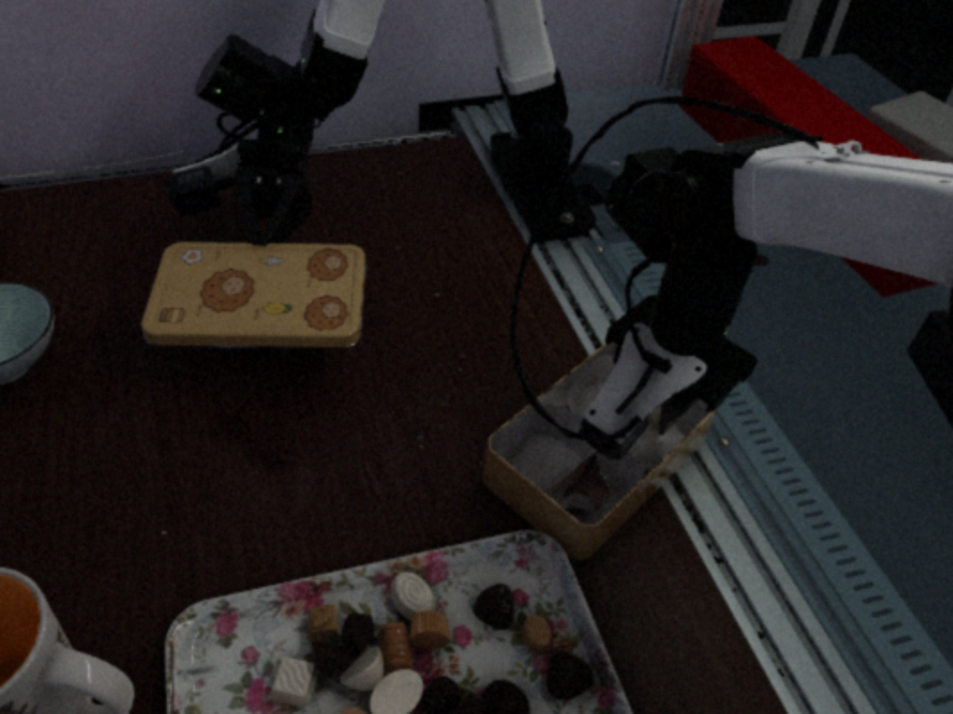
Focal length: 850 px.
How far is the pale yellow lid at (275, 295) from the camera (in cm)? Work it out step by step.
Physical size ≈ 19.3 cm
Edge pixels: (150, 293), (363, 297)
Size in the image = √((363 − 150)² + (297 − 293)²) = 213 px
Distance = focal length × physical size ÷ size in the image = 850 × 19.3 ÷ 213 = 77.0 cm
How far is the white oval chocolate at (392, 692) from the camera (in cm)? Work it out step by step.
Physical size ≈ 2.9 cm
Edge pixels: (380, 680), (411, 711)
Size in the image = √((411 − 380)² + (711 − 680)²) = 44 px
Distance = focal length × physical size ÷ size in the image = 850 × 2.9 ÷ 44 = 56.0 cm
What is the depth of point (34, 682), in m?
0.490
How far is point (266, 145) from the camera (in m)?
0.835
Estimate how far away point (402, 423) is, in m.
0.771
